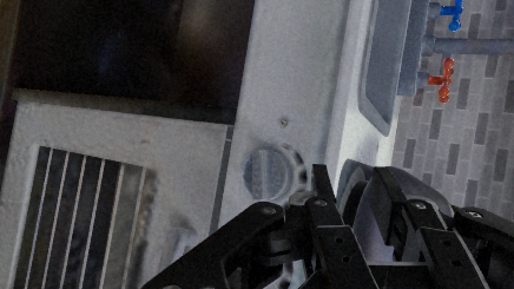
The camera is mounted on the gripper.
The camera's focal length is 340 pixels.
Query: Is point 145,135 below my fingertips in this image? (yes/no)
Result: no
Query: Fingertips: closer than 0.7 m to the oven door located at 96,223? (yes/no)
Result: yes
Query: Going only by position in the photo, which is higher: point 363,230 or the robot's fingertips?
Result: the robot's fingertips
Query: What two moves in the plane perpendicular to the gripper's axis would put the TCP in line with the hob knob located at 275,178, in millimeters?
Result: left: 40 mm / down: 37 mm
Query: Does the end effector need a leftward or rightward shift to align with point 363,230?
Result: right
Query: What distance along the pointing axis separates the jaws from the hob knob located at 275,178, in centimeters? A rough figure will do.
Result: roughly 8 cm
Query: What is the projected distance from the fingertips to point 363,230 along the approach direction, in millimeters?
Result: roughly 56 mm
